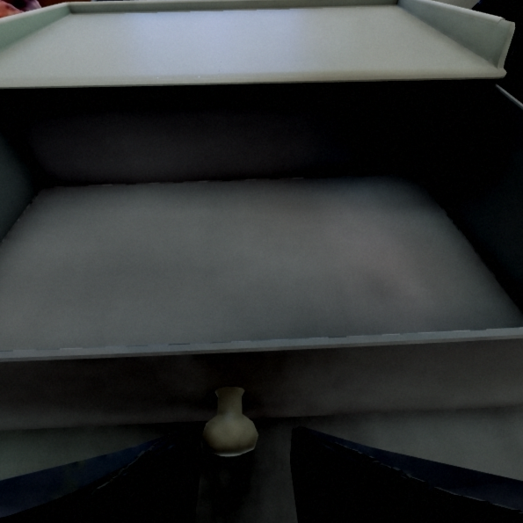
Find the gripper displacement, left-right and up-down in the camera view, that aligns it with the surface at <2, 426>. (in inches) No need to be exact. 3 in left and 1 in down should do it.
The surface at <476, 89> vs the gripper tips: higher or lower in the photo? In the photo, the surface at <476, 89> appears higher than the gripper tips.
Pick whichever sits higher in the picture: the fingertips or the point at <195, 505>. In the picture, the fingertips appear higher than the point at <195, 505>.
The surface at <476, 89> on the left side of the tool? Nope
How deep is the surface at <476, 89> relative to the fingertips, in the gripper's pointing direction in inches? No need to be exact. Approx. 4 in.
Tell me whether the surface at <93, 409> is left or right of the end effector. Pretty sure it's left.
